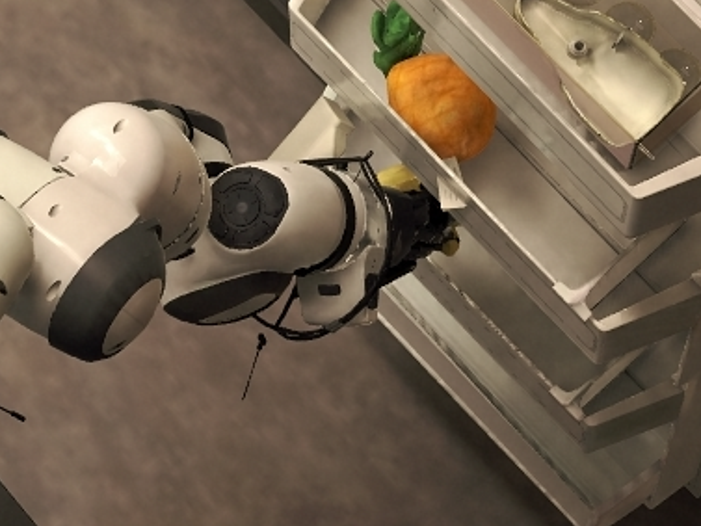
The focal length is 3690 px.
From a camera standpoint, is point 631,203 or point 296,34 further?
point 296,34

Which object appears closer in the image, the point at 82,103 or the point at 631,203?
the point at 631,203

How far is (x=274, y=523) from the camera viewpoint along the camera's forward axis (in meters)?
3.910

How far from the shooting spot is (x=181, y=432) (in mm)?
3940

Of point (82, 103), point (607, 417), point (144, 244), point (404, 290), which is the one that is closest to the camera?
point (144, 244)

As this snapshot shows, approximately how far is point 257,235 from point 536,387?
0.467 meters

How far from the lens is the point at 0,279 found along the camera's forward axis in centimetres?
257.6

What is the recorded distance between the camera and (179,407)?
155.43 inches

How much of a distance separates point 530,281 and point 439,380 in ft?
2.299

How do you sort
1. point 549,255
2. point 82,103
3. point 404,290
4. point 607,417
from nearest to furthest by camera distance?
point 549,255
point 607,417
point 404,290
point 82,103

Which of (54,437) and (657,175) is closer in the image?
(657,175)

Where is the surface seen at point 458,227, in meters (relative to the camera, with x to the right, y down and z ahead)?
(0.100, -0.033, 3.435)

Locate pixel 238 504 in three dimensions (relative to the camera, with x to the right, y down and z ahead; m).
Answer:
(-0.118, 0.257, 3.916)

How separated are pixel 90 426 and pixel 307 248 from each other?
3.231ft

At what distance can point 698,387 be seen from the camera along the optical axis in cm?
331.6

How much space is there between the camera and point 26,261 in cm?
259.7

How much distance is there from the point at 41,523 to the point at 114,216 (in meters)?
1.282

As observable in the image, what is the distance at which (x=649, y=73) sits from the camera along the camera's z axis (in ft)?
8.996

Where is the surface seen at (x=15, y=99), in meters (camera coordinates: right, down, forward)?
(-0.368, -0.180, 4.052)

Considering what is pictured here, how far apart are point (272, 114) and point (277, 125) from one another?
0.014 metres

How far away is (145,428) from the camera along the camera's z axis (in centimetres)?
394.2

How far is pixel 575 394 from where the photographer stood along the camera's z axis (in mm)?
3288

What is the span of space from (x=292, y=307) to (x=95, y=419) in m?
0.244
